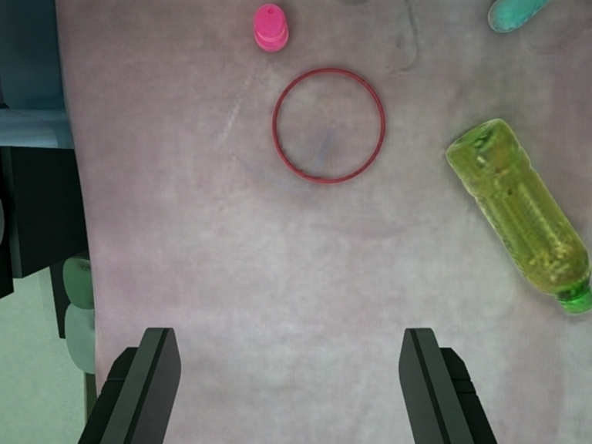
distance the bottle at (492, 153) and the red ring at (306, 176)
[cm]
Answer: Estimated: 17.6cm.
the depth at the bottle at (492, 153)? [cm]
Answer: About 39.3cm from the camera.
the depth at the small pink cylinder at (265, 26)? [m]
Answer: The camera is 0.386m from the small pink cylinder at (265, 26).
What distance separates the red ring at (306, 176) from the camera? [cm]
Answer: Estimated at 44.9cm.
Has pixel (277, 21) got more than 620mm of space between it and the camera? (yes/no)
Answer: no
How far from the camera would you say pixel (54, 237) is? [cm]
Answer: Pixel (54, 237) sits about 53.1cm away.
